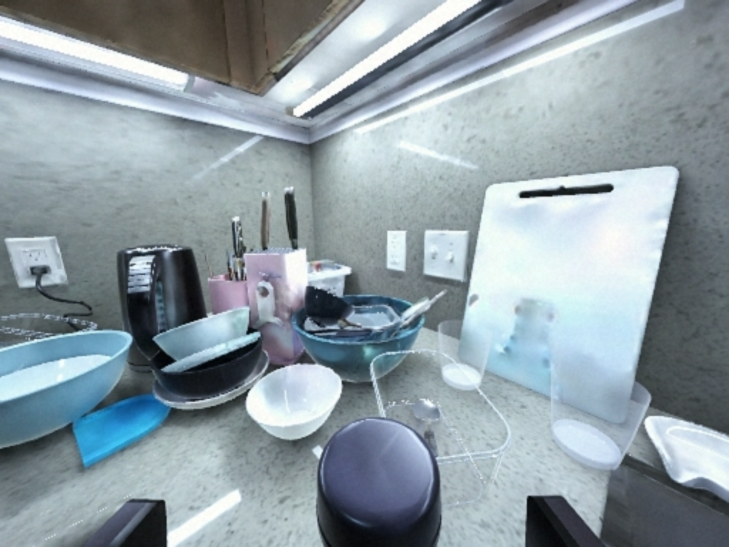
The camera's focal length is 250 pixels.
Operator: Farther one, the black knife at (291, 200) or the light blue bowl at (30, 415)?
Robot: the black knife
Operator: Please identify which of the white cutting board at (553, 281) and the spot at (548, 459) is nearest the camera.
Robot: the spot at (548, 459)
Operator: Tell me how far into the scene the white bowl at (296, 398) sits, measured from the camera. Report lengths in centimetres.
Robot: 40.0 centimetres
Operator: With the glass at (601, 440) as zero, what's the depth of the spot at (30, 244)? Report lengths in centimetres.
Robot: 27.7 centimetres
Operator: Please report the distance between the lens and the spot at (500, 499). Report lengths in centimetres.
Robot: 26.9 centimetres
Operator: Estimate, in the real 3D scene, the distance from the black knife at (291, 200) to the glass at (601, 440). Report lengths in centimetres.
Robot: 58.9 centimetres
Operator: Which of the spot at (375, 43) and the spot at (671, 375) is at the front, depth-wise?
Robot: the spot at (671, 375)
